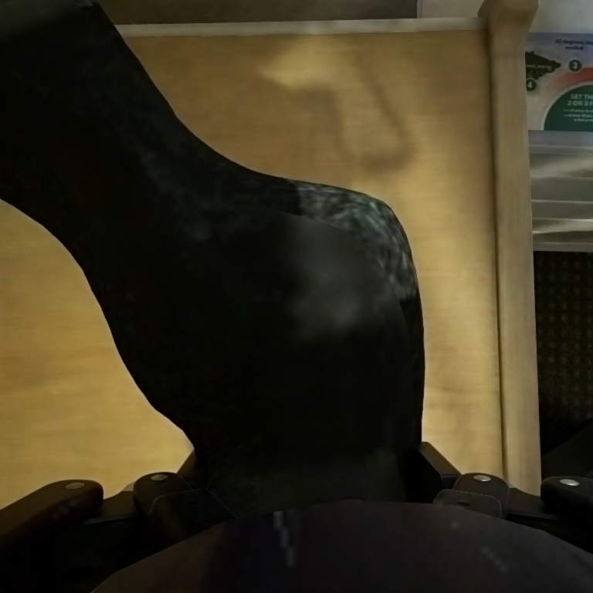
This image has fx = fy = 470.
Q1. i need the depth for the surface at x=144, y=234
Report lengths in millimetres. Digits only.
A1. 121

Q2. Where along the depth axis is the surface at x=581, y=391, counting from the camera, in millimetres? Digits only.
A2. 947

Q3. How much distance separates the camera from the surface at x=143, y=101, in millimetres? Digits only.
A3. 132

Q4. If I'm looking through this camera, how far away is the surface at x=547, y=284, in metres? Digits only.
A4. 0.962

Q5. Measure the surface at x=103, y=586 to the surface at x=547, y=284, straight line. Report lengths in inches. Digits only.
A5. 41.9

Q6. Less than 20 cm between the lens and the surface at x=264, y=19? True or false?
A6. false

